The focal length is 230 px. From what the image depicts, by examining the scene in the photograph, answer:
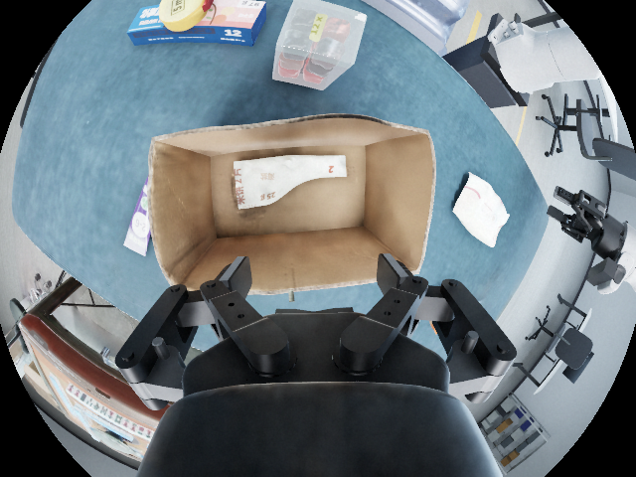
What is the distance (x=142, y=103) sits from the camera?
0.749ft

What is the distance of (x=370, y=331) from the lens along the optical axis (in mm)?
60

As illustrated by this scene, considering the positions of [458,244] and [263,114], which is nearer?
[263,114]

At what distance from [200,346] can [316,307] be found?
0.246 metres

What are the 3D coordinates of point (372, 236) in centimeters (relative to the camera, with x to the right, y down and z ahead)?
(7.3, -0.3, 29.9)

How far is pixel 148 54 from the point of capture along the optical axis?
0.200m

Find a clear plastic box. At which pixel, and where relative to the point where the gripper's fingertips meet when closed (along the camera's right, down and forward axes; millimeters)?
(325,73), offset (11, -204, 55)

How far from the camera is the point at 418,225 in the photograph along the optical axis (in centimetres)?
19.9

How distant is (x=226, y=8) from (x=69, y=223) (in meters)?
0.460

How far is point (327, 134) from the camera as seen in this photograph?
0.204 meters

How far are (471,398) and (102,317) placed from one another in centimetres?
195.5

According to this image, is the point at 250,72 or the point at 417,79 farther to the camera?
the point at 417,79

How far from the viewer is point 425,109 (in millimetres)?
306

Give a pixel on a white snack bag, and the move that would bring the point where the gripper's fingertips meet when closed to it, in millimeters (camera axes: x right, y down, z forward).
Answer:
(264,191), offset (-66, -79, 128)

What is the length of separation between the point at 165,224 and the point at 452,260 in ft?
1.562

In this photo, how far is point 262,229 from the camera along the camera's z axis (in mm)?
317

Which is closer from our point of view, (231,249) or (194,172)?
(194,172)

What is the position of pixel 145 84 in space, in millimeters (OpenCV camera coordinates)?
(-265, -236, 219)

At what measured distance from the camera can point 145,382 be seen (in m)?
0.048
